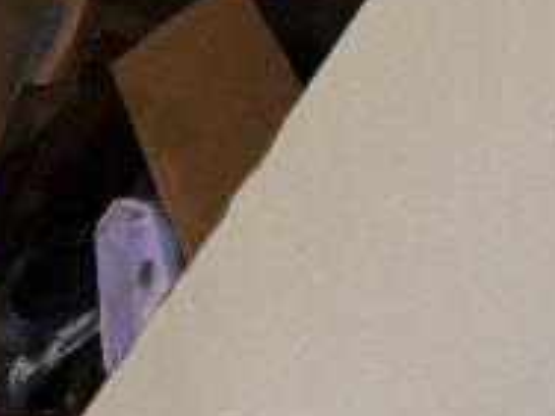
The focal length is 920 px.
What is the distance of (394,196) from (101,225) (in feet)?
2.393

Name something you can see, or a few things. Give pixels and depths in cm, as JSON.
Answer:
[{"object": "dark plastic bag", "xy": [69, 302], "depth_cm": 127.1}]

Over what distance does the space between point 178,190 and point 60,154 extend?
289mm

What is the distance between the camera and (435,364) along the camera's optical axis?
417 millimetres

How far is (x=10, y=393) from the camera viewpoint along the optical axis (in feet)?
4.155

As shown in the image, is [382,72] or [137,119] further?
[137,119]

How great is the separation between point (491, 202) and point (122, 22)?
0.801 meters

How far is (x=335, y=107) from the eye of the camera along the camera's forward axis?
19.39 inches

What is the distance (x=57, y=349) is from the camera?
1.260m

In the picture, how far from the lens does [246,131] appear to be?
959mm

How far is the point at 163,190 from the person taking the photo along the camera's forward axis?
971mm

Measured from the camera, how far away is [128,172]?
1.257m

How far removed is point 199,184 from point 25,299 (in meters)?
0.391

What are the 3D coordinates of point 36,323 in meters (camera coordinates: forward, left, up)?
(1.254, 0.330, -0.158)

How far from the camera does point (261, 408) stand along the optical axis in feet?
1.636

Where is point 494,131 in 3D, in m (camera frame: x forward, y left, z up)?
(0.414, -0.098, 0.034)
